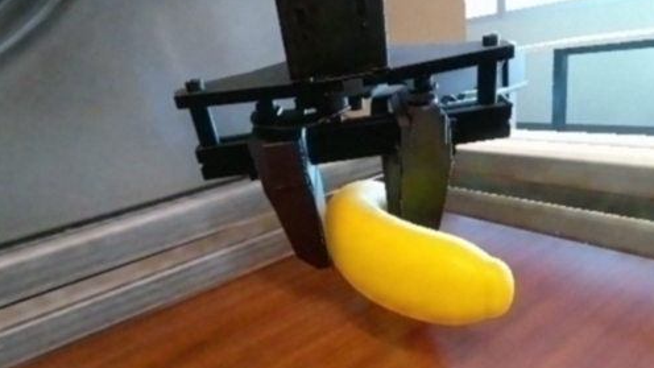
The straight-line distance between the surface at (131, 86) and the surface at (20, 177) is 49 millimeters.
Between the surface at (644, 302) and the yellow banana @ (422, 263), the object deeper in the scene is the surface at (644, 302).
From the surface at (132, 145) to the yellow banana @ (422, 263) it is 121 millimeters.
